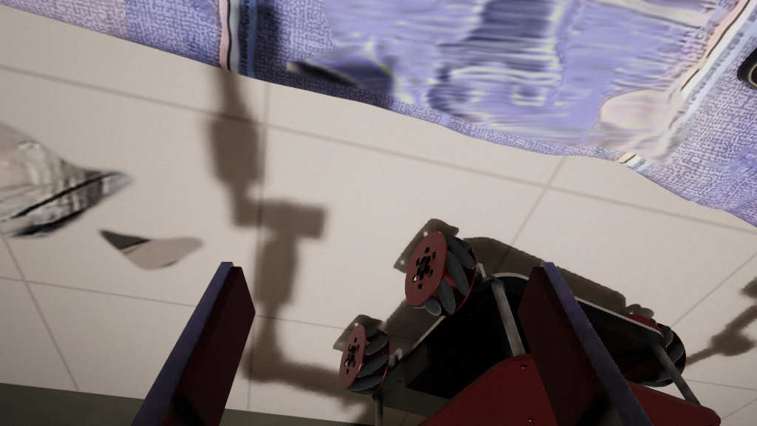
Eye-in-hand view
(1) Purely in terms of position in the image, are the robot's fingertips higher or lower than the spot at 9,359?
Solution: Higher
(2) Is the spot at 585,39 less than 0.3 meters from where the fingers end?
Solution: Yes
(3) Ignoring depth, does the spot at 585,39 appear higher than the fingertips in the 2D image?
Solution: Yes
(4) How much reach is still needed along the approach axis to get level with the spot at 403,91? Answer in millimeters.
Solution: 186 millimeters
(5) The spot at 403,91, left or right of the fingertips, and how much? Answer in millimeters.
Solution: Right: 15 millimeters
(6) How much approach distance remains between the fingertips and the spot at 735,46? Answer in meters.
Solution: 0.17 meters
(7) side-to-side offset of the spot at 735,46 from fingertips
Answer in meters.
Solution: Right: 0.23 meters
